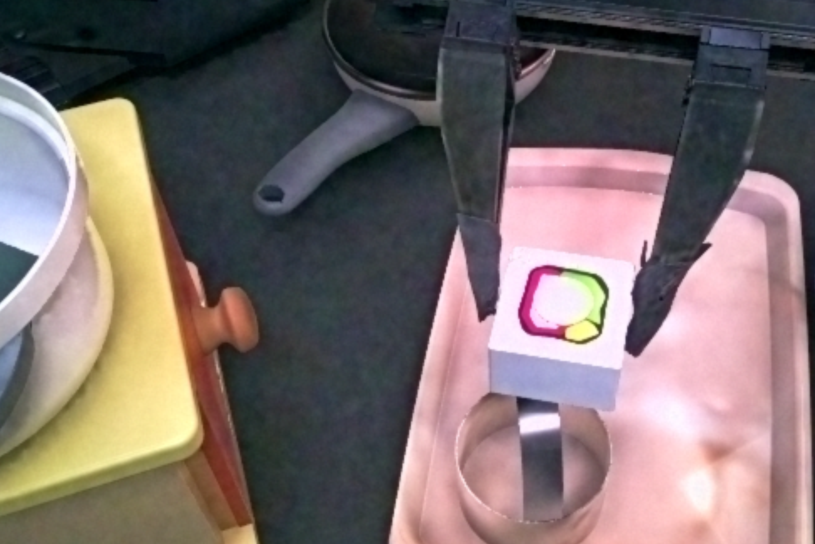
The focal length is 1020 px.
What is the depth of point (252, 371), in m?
0.427
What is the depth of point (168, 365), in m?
0.300
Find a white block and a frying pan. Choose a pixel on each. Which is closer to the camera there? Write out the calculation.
White block: pixel (555, 321), depth ~ 28.4 cm
Frying pan: pixel (332, 140), depth ~ 45.4 cm
Depths: 28.4 < 45.4
Closer: white block
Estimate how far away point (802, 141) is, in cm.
49.9
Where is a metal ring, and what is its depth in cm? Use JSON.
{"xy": [547, 502], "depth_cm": 33.7}
